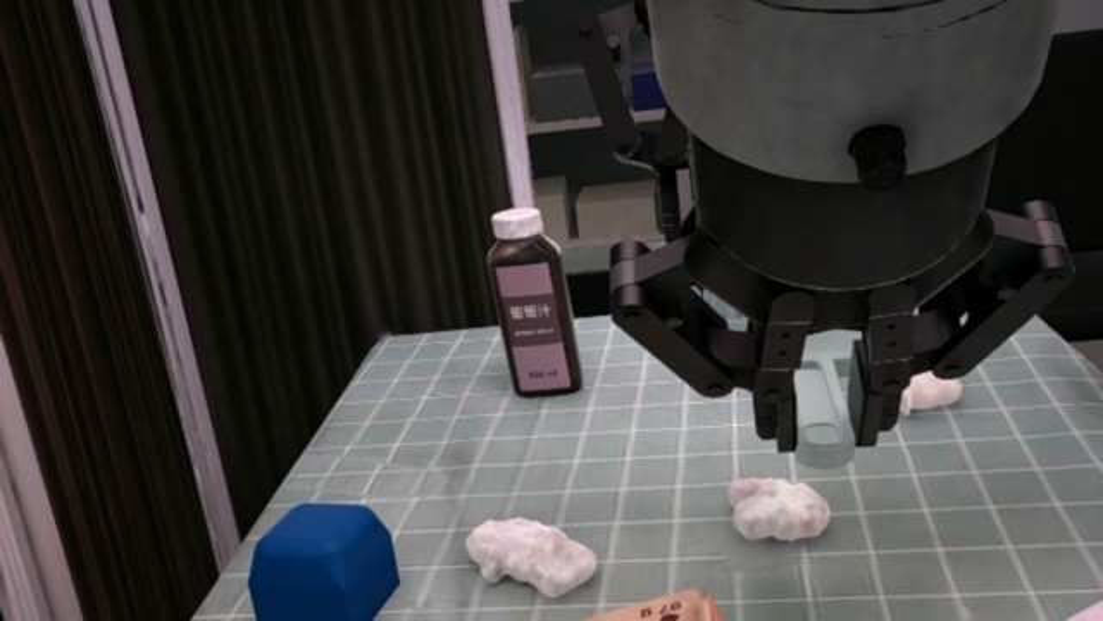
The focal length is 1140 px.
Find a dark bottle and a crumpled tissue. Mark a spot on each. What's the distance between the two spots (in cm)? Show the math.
Dark bottle: at (545, 349), depth ≈ 94.6 cm
Crumpled tissue: at (757, 506), depth ≈ 69.8 cm
Gap across the image ≈ 15.8 cm
Depth gap = 94.6 - 69.8 = 24.8 cm
Distance = √(gap across the image² + depth gap²) = √(15.8² + 24.8²) = 29.4 cm
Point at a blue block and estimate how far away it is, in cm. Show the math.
Location: (352, 578)
Opposite edges: (251, 561), (395, 561)
Size in pixels = 395 - 251 = 144 px
Real size ≈ 8.8 cm
Distance from the camera = focal length × real size / size in pixels = 1140 × 8.8 / 144 = 69.7 cm
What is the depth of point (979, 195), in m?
0.27
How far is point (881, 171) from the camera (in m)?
0.22
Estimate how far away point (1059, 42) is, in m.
1.48
